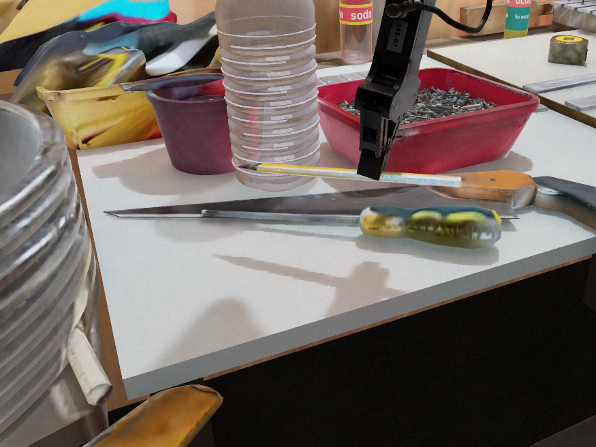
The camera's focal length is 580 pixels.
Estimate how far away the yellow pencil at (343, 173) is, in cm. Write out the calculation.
Real size ~ 18.4 cm
Edge pixels: (233, 165), (461, 182)
Apparent size = sqrt((461 - 233)**2 + (182 - 165)**2) = 229 px
Depth = focal length * real size / apparent size = 580 * 18.4 / 229 = 46.6 cm
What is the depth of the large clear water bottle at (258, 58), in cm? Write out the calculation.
Real size ~ 8.4 cm
Edge pixels: (221, 60), (314, 57)
Apparent size = sqrt((314 - 221)**2 + (60 - 57)**2) = 93 px
Depth = focal length * real size / apparent size = 580 * 8.4 / 93 = 52.4 cm
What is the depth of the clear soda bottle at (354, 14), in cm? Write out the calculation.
Real size ~ 5.4 cm
Edge pixels: (340, 14), (372, 14)
Apparent size = 372 - 340 = 32 px
Depth = focal length * real size / apparent size = 580 * 5.4 / 32 = 97.9 cm
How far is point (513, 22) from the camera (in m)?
1.109
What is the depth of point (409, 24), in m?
0.381
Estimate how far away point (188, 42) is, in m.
0.729
